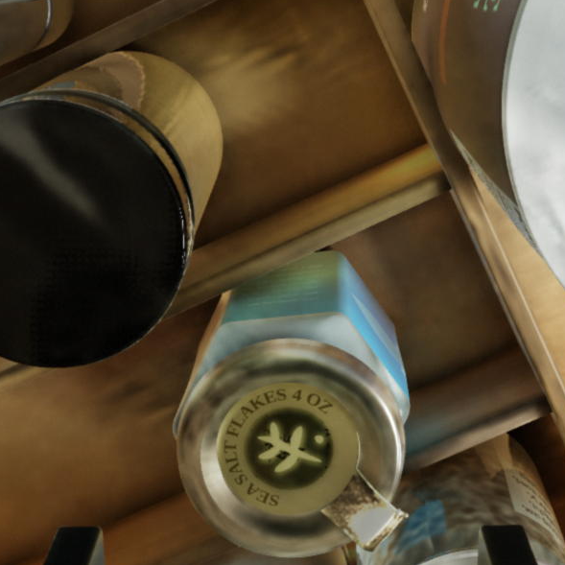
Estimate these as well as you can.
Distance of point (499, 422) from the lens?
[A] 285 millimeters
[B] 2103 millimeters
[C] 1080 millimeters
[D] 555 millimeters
A

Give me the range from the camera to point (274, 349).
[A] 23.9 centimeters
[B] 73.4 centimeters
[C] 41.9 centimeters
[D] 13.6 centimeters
A

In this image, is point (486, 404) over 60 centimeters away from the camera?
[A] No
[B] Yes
A

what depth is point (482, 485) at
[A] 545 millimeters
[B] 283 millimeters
B

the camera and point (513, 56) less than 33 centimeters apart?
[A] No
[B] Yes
B

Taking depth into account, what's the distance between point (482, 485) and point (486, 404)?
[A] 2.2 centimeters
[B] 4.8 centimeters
A

